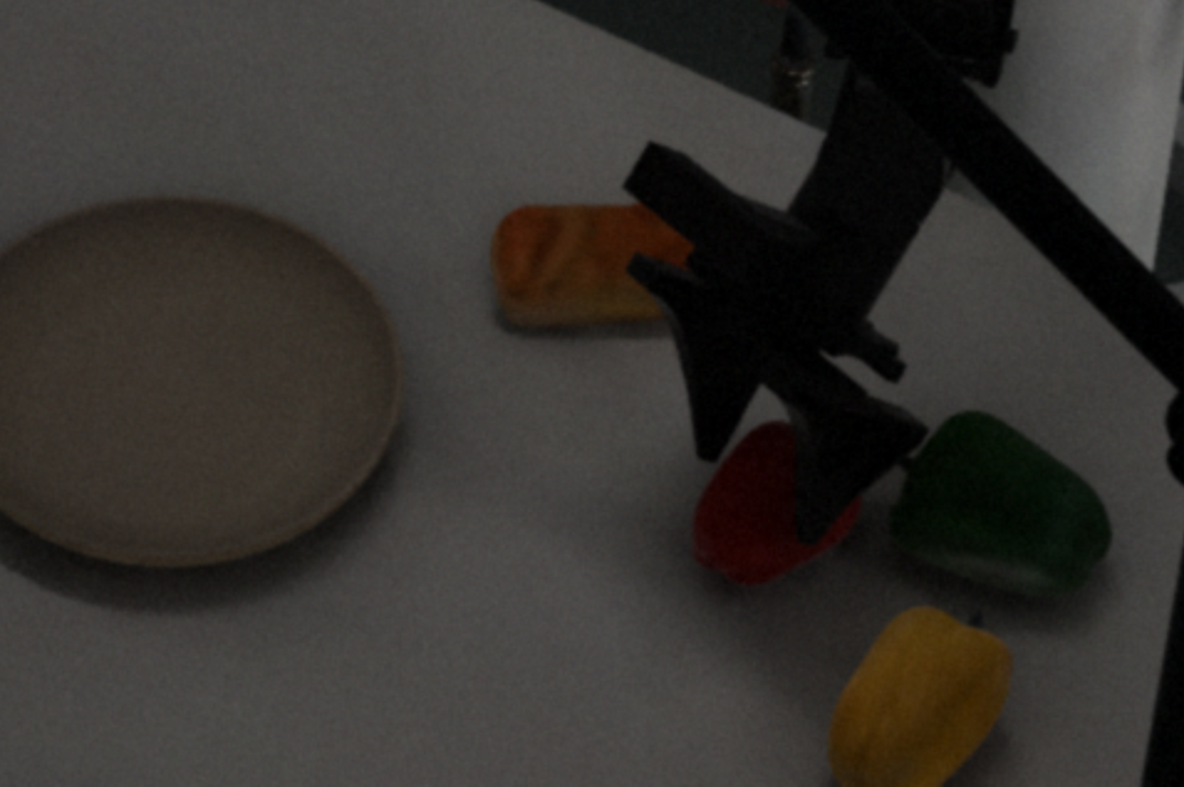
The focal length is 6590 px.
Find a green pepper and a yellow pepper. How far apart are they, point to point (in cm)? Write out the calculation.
Green pepper: at (982, 520), depth ≈ 304.4 cm
Yellow pepper: at (935, 694), depth ≈ 296.7 cm
Gap in the image plane ≈ 7.8 cm
Depth gap = 304.4 - 296.7 = 7.7 cm
Distance = √(gap in the image plane² + depth gap²) = √(7.8² + 7.7²) = 11.0 cm
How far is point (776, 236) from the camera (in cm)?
292.0
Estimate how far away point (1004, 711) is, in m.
3.040
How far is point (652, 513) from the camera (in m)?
3.104
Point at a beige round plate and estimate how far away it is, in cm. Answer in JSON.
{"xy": [90, 389], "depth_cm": 312.5}
